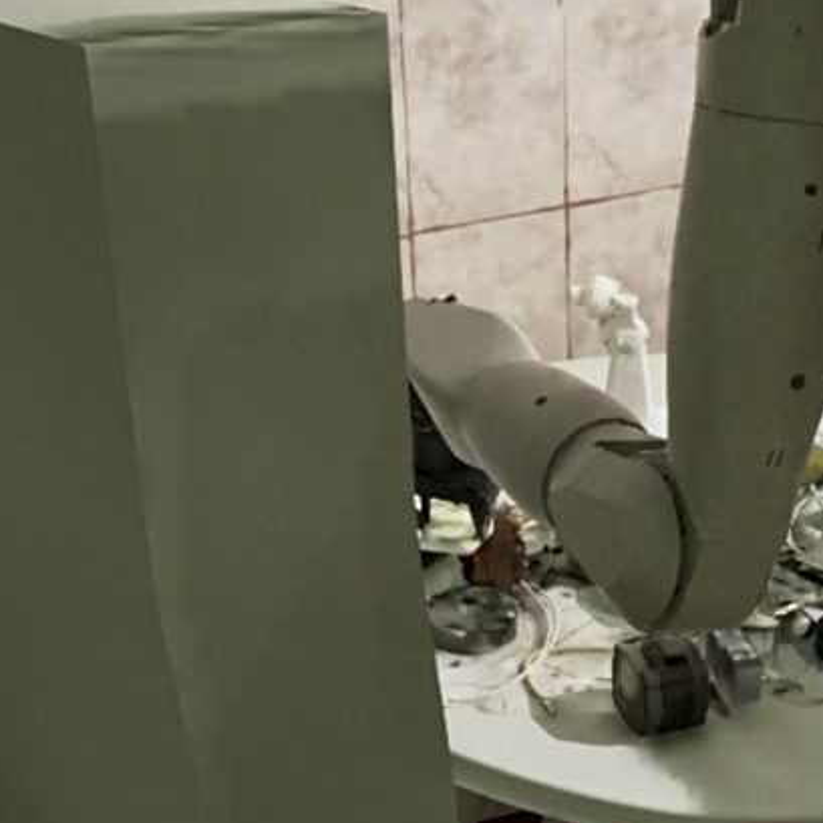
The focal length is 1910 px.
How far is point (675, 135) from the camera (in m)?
2.378
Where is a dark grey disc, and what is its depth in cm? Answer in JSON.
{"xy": [479, 612], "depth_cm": 177.2}
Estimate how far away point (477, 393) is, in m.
1.441
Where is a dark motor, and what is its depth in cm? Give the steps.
Position in the image: (648, 693)
Edge pixels: (611, 693), (762, 663)
Span in pixels = √((762 - 611)² + (693 - 663)²) = 154 px
Physical span ≈ 13.2 cm
Distance from the camera = focal length · physical span / span in pixels = 1910 · 13.2 / 154 = 163.7 cm
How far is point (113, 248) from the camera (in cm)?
111.7
